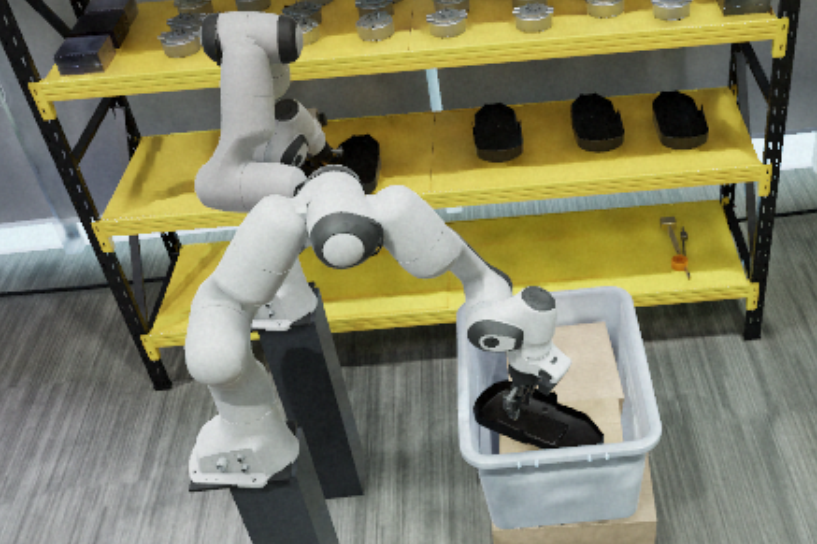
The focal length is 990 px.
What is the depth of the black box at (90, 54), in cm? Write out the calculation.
Actual size ≈ 15.0 cm
Opposite edges: (54, 57), (115, 52)
Apparent size = √((115 − 54)² + (57 − 52)²) = 61 px
Depth = focal length × actual size / apparent size = 990 × 15.0 / 61 = 243.4 cm
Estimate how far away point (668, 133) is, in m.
2.887
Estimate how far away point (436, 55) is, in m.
2.471
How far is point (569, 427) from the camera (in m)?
2.282
